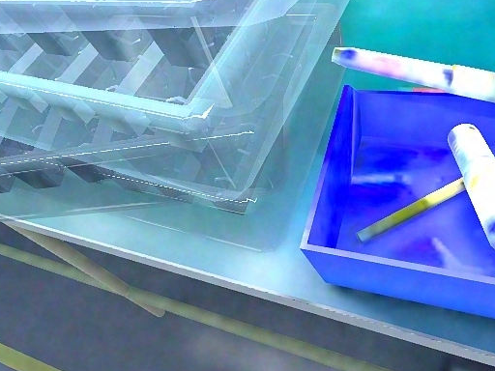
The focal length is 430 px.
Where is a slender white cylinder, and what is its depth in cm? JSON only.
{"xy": [386, 67], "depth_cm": 26.7}
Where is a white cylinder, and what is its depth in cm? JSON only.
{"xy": [467, 147], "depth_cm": 24.8}
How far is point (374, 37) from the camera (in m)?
0.363
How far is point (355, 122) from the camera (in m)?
0.285
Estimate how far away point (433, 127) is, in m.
0.286
